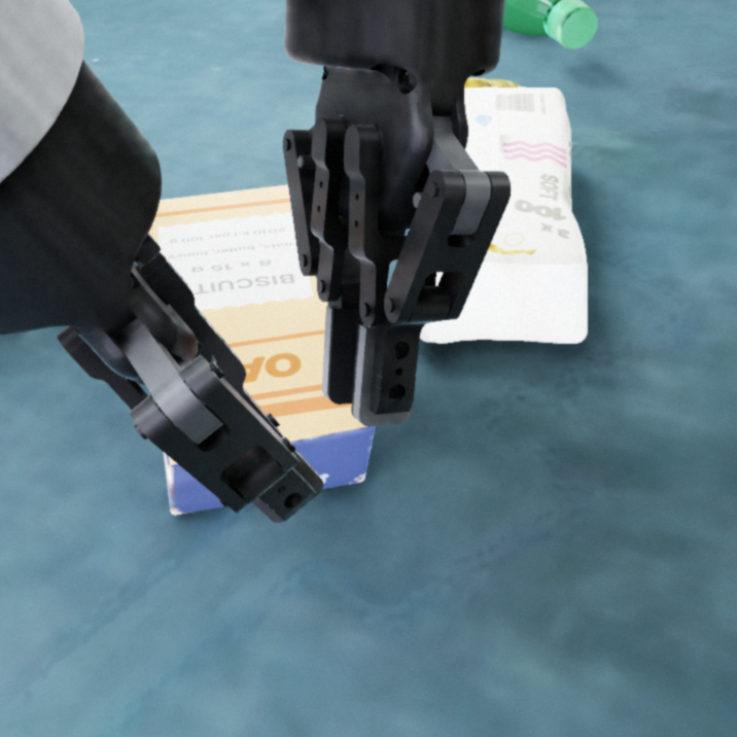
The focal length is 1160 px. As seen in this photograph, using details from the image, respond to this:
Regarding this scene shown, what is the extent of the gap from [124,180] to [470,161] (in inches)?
4.66

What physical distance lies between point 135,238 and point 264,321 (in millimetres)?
250

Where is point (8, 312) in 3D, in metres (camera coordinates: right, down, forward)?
(-0.094, -0.015, 0.304)

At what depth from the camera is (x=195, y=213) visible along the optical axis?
631 millimetres

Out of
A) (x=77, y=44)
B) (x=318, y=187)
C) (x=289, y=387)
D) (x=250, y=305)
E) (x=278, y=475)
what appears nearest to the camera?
(x=77, y=44)

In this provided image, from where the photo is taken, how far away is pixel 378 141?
0.391 metres

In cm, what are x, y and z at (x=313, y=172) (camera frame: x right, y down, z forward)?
(-2.2, -7.7, 45.6)

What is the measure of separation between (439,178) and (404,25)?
51 mm

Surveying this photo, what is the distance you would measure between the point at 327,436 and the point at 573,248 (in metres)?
0.163

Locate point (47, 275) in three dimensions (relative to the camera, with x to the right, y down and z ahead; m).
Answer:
(-0.082, -0.024, 0.297)

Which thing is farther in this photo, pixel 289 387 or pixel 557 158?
pixel 557 158

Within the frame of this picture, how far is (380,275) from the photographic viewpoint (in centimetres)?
40.1

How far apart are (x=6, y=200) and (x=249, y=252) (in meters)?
0.324

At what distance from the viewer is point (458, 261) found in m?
0.379

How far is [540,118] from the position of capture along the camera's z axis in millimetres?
661

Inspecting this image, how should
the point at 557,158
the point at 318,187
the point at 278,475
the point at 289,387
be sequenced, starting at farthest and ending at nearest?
1. the point at 557,158
2. the point at 289,387
3. the point at 318,187
4. the point at 278,475

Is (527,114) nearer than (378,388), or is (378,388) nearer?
(378,388)

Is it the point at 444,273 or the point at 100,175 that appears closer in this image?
the point at 100,175

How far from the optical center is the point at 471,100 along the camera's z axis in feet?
2.237

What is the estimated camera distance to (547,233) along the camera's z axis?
575 millimetres

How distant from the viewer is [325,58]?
0.377m

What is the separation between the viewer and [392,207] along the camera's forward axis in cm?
39.4

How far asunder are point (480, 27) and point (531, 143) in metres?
0.269
